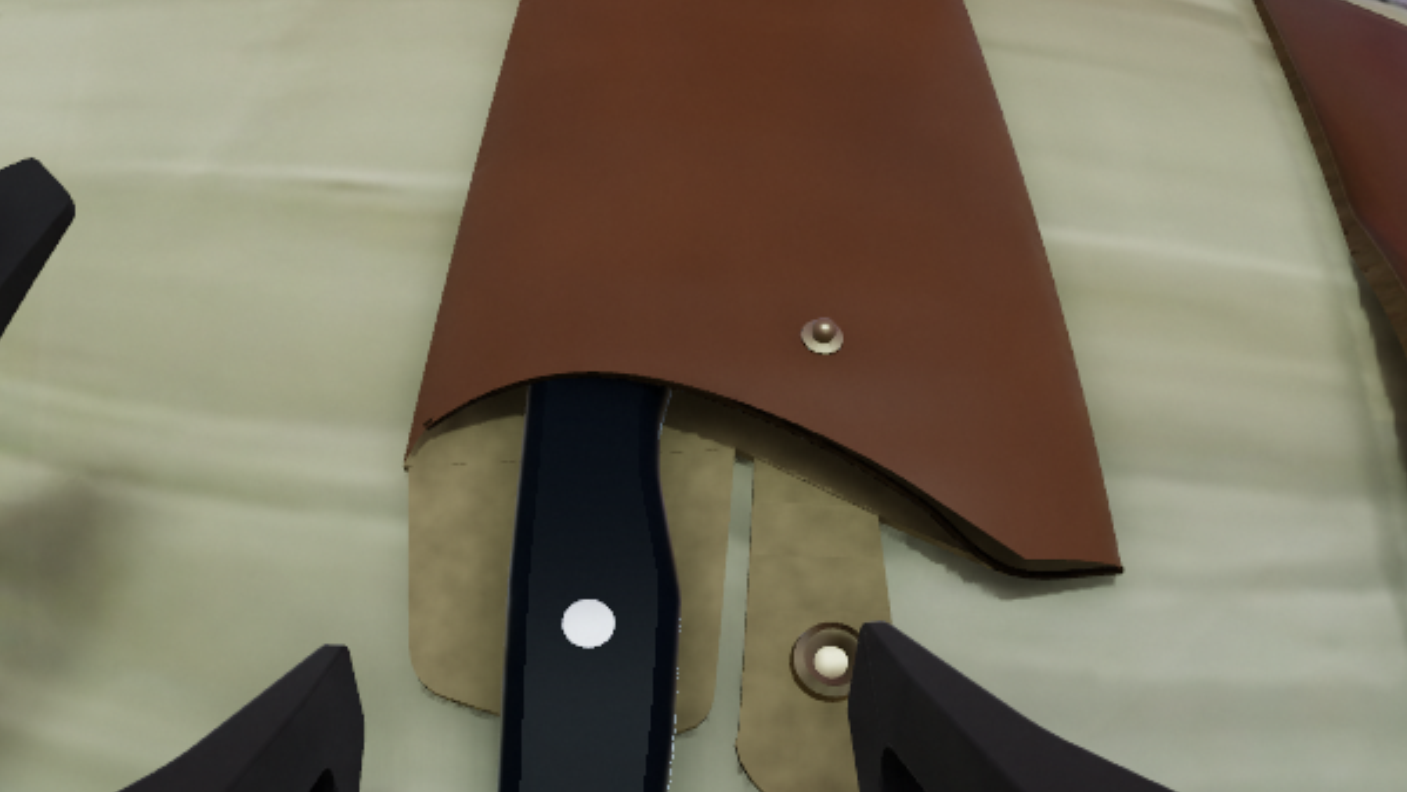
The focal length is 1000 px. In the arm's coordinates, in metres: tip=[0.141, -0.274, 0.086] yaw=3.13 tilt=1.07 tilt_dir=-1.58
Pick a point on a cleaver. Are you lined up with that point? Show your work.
Cleaver: pixel (571, 692)
Where the gripper would land if lowered vertically: (603, 734)
Gap right in the picture ≈ -0.004 m
Gap up in the picture ≈ 0.007 m
Picture right, in the arm's axes = (cos(yaw), sin(yaw)) = (cos(3.13), sin(3.13)) = (-1.000, 0.012)
Picture up, in the arm's axes = (-sin(yaw), cos(yaw)) = (-0.012, -1.000)
Move = gap right × picture right + gap up × picture up = -0.004 × (-1.000, 0.012) + 0.007 × (-0.012, -1.000) = (0.004, -0.007) m
New position = tip + move = (0.141, -0.274) + (0.004, -0.007) = (0.145, -0.281) m
Length of the move = √(0.004² + (-0.007)²) = 0.008 m
Lined up (within 0.02 m)? 0.008 < 0.02, so yes
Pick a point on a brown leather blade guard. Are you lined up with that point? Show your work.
Brown leather blade guard: pixel (644, 191)
Where the gripper would land if lowered vertically: (603, 734)
Gap right in the picture ≈ 0.009 m
Gap up in the picture ≈ 0.102 m
Picture right, in the arm's axes = (cos(yaw), sin(yaw)) = (cos(3.13), sin(3.13)) = (-1.000, 0.012)
Picture up, in the arm's axes = (-sin(yaw), cos(yaw)) = (-0.012, -1.000)
Move = gap right × picture right + gap up × picture up = 0.009 × (-1.000, 0.012) + 0.102 × (-0.012, -1.000) = (-0.010, -0.102) m
New position = tip + move = (0.141, -0.274) + (-0.010, -0.102) = (0.131, -0.376) m
Length of the move = √((-0.010)² + (-0.102)²) = 0.102 m
Lined up (within 0.02 m)? 0.102 ≥ 0.02, so no
